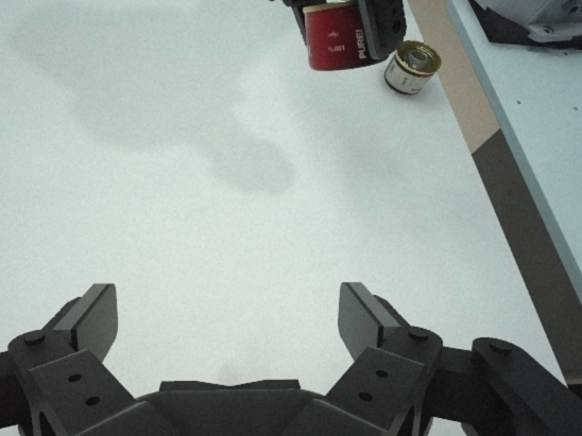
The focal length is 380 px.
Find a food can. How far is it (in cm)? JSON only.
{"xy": [404, 73], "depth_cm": 42.6}
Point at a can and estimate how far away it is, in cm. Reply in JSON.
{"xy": [334, 19], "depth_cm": 21.7}
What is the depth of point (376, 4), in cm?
20.0
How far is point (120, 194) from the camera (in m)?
0.34
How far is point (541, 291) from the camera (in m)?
0.58
